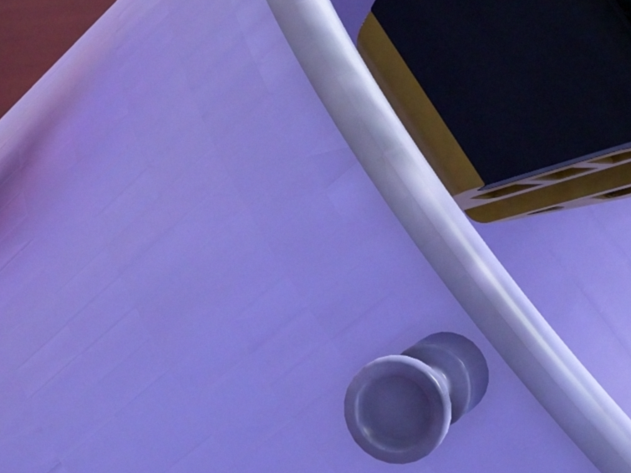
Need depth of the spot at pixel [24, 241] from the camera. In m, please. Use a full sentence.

The spot at pixel [24, 241] is at a depth of 0.437 meters.

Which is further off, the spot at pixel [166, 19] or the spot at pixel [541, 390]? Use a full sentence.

Depth comparison of the spot at pixel [166, 19] and the spot at pixel [541, 390]: the farther is the spot at pixel [166, 19].

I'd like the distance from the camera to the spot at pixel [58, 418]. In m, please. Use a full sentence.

In this image, the depth of the spot at pixel [58, 418] is roughly 0.423 meters.

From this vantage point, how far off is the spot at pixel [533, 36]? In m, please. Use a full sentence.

The spot at pixel [533, 36] appears at a camera distance of 0.437 meters.

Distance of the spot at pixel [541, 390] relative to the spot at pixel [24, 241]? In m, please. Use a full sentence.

As the crow flies, the spot at pixel [24, 241] to the spot at pixel [541, 390] is 0.100 meters.

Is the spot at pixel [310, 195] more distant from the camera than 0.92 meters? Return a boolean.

false

